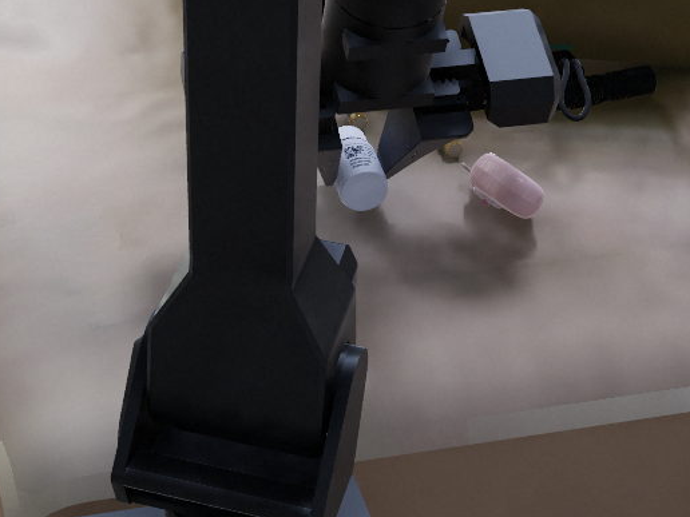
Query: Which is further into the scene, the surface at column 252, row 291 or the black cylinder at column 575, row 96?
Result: the black cylinder at column 575, row 96
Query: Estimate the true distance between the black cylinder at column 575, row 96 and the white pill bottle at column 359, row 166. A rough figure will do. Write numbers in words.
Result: seventeen centimetres
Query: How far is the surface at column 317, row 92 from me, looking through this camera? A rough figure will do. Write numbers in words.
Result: sixty-one centimetres
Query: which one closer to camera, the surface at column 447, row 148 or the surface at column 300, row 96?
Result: the surface at column 300, row 96
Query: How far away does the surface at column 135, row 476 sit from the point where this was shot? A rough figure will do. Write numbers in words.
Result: sixty-seven centimetres
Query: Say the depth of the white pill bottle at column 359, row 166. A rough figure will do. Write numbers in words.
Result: ninety-four centimetres
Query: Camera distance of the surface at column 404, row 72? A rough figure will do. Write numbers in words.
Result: eighty-six centimetres
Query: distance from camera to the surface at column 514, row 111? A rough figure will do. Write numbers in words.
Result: ninety centimetres
